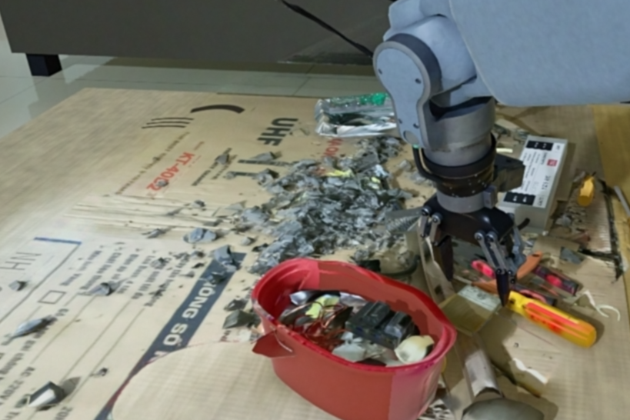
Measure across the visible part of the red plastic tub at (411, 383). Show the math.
Physical size ≈ 18.7 cm
Edges: (253, 308), (439, 376)
Apparent size = √((439 - 253)² + (376 - 308)²) = 198 px
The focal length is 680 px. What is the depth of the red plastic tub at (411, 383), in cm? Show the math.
Distance = focal length × physical size / apparent size = 680 × 18.7 / 198 = 64.2 cm
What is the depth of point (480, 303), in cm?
72.9
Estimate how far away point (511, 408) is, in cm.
61.2
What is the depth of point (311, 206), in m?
0.965
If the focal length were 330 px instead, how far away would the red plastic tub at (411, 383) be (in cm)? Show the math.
Distance = focal length × physical size / apparent size = 330 × 18.7 / 198 = 31.2 cm
